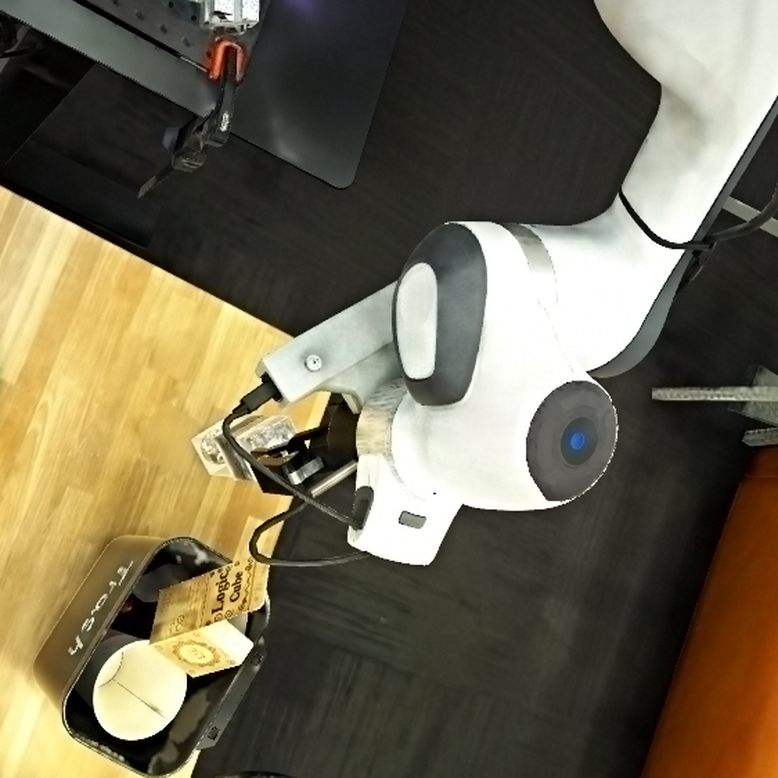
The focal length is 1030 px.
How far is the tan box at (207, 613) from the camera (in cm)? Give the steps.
True size ≈ 8.0 cm
Edges: (158, 603), (246, 622)
Apparent size = sqrt((246 - 158)^2 + (622 - 603)^2) = 90 px
Depth = focal length * true size / apparent size = 1030 * 8.0 / 90 = 91.6 cm
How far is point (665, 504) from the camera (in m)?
2.37
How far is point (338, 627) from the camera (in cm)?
197.0
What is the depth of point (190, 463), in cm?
104.9
